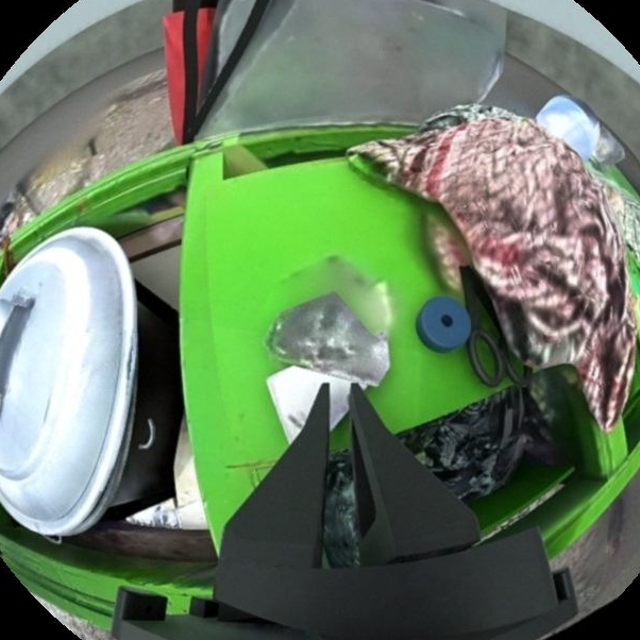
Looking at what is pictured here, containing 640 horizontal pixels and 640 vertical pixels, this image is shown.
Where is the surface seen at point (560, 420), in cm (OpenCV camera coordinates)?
(20.8, 8.8, 16.5)

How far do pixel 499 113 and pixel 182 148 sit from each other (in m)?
0.36

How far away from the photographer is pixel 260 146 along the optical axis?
0.24 meters

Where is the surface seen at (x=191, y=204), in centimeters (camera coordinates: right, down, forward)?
(-10.7, -9.6, 20.1)

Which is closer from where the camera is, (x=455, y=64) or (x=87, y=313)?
(x=87, y=313)

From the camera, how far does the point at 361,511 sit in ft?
0.28

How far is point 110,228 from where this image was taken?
9.55 inches

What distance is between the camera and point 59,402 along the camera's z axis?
108 mm

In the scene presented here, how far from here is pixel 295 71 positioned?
8.54 inches

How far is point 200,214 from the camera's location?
0.20 meters

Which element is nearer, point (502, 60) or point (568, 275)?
point (568, 275)

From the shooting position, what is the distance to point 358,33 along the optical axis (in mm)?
195

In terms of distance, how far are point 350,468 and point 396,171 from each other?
0.20 meters

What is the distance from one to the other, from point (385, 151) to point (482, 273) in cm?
11.5

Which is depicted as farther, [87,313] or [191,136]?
[191,136]

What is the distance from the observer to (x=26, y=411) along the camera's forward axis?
10.0cm

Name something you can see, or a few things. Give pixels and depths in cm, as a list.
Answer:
- blue tape roll (437, 333): 13.9 cm
- silver pot lid (61, 296): 13.3 cm
- crumpled red-white cloth (574, 263): 10.5 cm
- grey flat fragment (314, 327): 14.8 cm

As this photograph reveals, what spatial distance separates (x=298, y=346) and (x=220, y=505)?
0.10 meters
